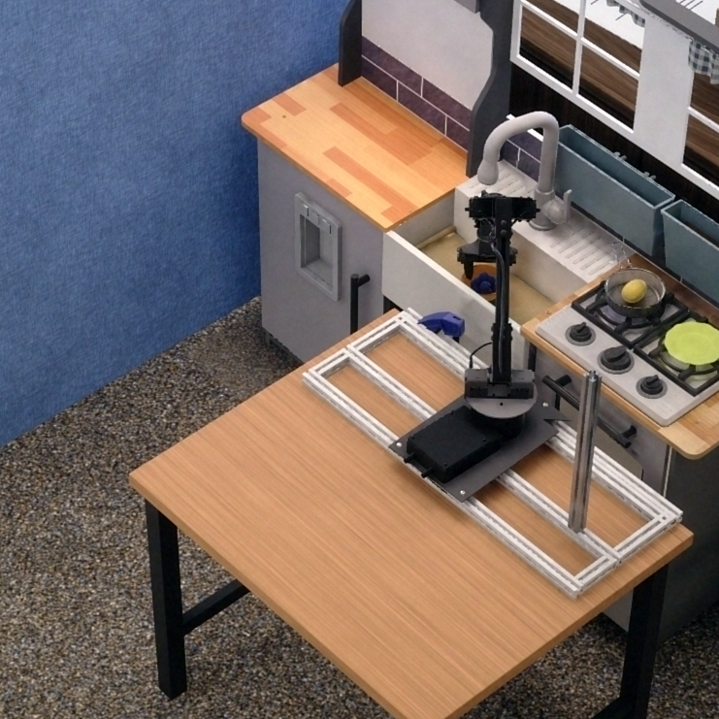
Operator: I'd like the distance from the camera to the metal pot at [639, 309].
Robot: 4.02 meters.
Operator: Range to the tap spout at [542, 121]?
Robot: 4.08 meters.
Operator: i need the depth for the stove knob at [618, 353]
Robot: 3.99 meters.
